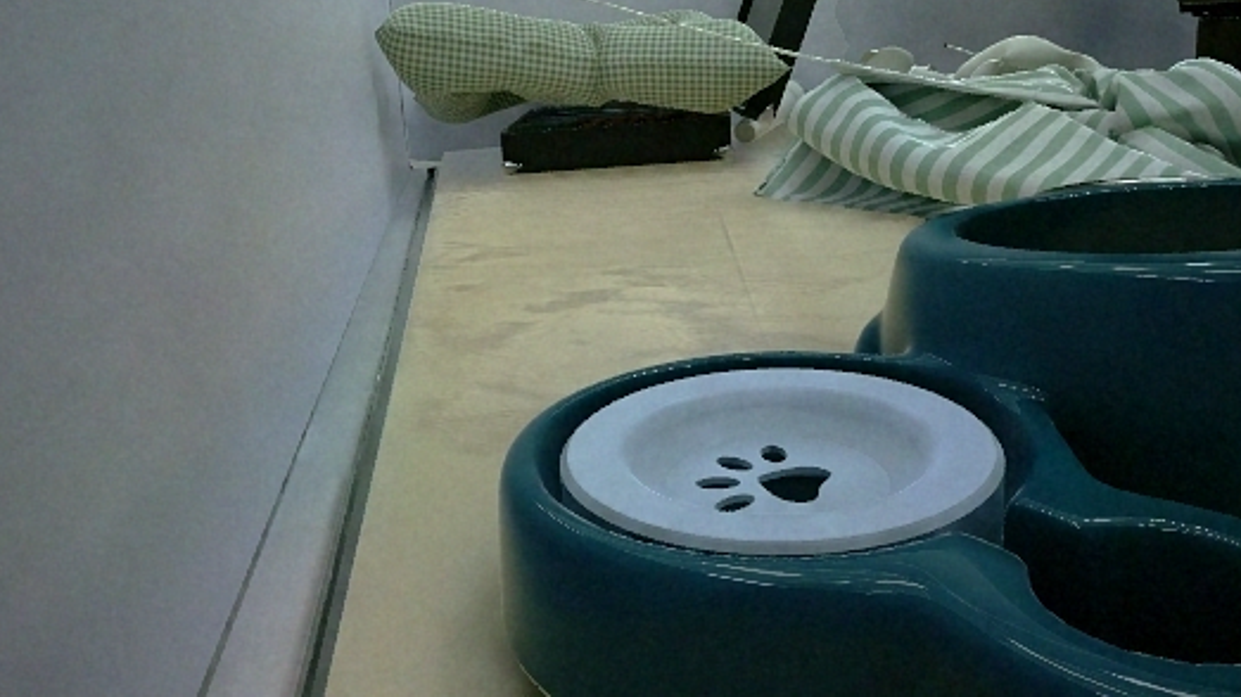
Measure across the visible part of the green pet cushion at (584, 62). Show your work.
Real size ~ 31.6 cm
Edges: (389, 62), (783, 62)
Size in pixels = 783 - 389 = 394 px
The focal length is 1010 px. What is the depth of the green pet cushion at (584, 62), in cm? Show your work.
Depth = focal length * real size / size in pixels = 1010 * 31.6 / 394 = 81.0 cm
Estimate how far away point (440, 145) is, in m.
1.164
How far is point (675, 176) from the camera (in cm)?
81.2
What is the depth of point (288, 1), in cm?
44.3
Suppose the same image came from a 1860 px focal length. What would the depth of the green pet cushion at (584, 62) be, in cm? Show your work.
Depth = focal length * real size / size in pixels = 1860 * 31.6 / 394 = 149.2 cm
